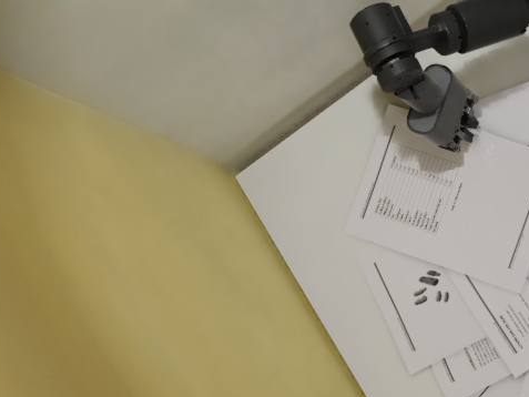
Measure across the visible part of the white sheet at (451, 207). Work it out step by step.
Actual size ≈ 21.2 cm
Endpoints: (432, 262), (479, 128)
Apparent size = √((479 − 432)² + (262 − 128)²) = 142 px
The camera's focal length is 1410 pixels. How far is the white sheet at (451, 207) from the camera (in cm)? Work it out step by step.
Depth = focal length × actual size ÷ apparent size = 1410 × 21.2 ÷ 142 = 210.5 cm
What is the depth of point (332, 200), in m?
2.215
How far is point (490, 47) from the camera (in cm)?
214.6
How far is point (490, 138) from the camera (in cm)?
211.1
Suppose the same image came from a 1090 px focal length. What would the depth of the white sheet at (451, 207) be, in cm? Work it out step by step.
Depth = focal length × actual size ÷ apparent size = 1090 × 21.2 ÷ 142 = 162.7 cm
